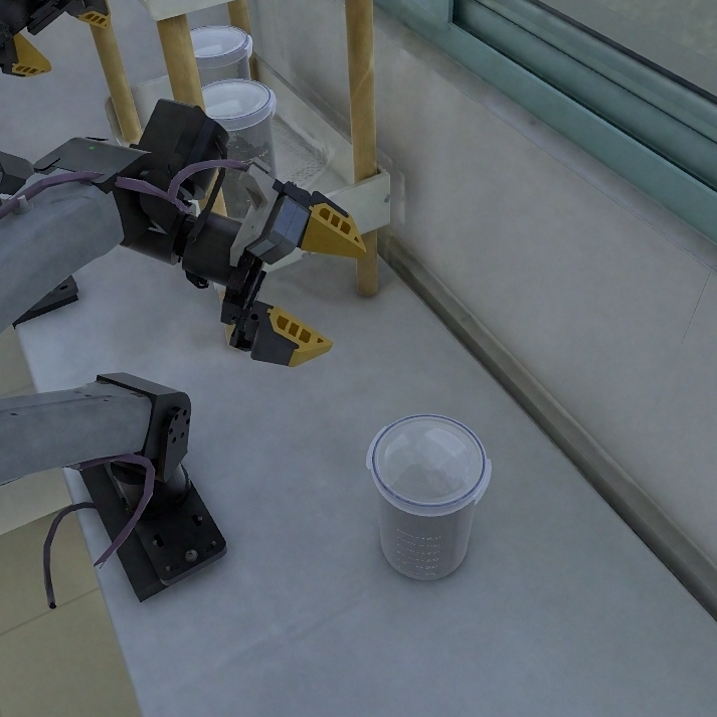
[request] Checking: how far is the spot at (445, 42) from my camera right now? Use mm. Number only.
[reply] 811
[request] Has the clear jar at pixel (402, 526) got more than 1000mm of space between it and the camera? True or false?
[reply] false
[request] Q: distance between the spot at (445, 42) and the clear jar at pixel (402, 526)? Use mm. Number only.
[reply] 520
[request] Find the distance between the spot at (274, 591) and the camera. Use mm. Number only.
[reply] 714
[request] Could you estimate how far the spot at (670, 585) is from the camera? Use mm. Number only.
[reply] 705
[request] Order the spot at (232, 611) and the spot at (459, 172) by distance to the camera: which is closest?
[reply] spot at (232, 611)
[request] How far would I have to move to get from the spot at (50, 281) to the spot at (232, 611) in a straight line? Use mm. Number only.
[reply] 364
